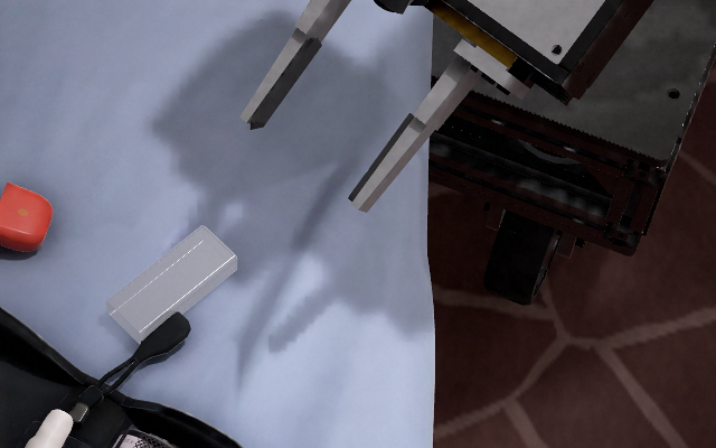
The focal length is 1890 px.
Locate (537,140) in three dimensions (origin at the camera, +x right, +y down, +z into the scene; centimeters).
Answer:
(13.4, -6.2, 141.0)

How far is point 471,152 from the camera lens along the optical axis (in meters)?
1.493

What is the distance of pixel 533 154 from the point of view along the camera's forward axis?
4.988 feet

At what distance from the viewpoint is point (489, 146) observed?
1486mm

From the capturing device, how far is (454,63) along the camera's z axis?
78.9 cm

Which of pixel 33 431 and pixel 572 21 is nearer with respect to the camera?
pixel 572 21

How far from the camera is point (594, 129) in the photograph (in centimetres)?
138.0

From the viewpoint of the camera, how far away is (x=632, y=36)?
4.675 feet

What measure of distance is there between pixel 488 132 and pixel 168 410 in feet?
2.417

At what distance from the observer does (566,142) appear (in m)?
1.397

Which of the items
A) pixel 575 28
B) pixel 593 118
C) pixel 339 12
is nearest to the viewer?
pixel 575 28

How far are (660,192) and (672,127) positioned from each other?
5.4cm

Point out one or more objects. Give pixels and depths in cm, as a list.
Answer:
- red cap (29,220): 88.5 cm
- clear plastic container (149,310): 86.6 cm

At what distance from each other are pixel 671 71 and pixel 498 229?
1.007 feet

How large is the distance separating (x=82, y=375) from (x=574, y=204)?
67.9 centimetres

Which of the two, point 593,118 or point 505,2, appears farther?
point 593,118

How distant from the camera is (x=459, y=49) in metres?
0.780

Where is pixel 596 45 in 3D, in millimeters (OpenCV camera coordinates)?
(97, -73, 770)
